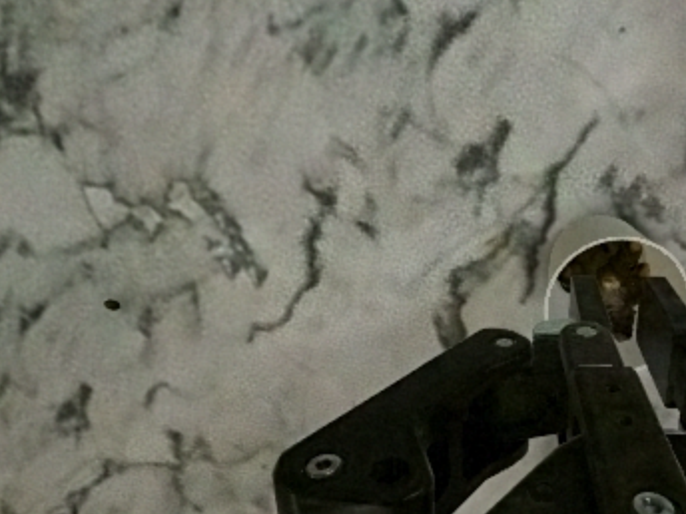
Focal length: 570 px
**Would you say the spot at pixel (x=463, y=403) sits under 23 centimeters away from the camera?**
yes

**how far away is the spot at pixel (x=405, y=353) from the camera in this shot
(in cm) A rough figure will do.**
25

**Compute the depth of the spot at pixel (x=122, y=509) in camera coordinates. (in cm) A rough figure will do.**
32

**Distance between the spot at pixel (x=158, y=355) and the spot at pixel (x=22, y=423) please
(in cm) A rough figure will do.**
8

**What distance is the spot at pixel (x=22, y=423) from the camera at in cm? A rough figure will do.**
32

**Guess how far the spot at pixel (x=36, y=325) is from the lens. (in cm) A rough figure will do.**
30

